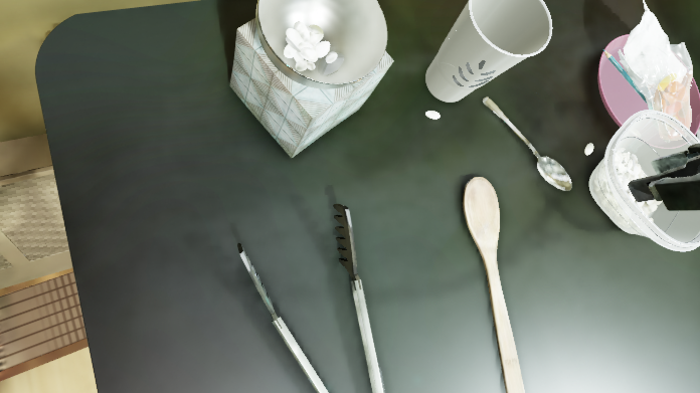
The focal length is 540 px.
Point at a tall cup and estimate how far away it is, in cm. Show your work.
Pixel: (499, 22)
Edges: (463, 8), (502, 72)
Size in the image = √((502 − 463)² + (72 − 8)²) = 75 px
Real size ≈ 8.4 cm
Distance from the camera = focal length × real size / size in the image = 540 × 8.4 / 75 = 60.5 cm
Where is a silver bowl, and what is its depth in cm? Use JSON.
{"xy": [354, 35], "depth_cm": 53.6}
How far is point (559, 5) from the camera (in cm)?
83.3
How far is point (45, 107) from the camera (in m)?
0.550
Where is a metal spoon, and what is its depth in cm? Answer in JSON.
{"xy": [563, 179], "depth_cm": 71.7}
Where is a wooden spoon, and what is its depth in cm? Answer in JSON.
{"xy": [488, 229], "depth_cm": 65.4}
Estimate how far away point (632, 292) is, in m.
0.700
